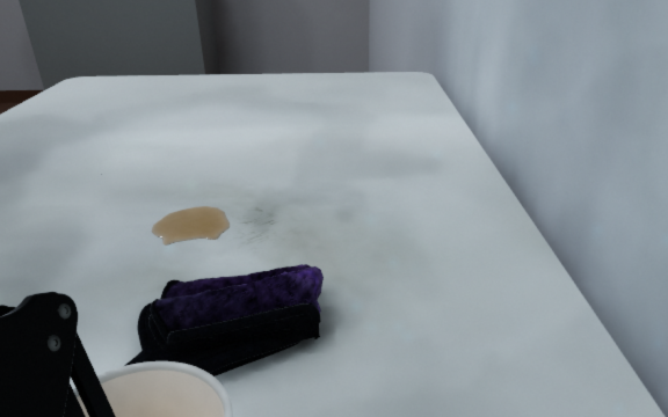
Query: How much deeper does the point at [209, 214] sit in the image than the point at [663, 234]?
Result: Around 20.0 centimetres, I think.
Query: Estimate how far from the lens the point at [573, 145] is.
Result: About 44.7 centimetres.
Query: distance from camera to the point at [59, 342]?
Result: It's 15.4 centimetres away.
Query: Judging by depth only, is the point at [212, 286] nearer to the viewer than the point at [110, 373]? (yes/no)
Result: No
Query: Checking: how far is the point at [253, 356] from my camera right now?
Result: Roughly 32.9 centimetres from the viewpoint.
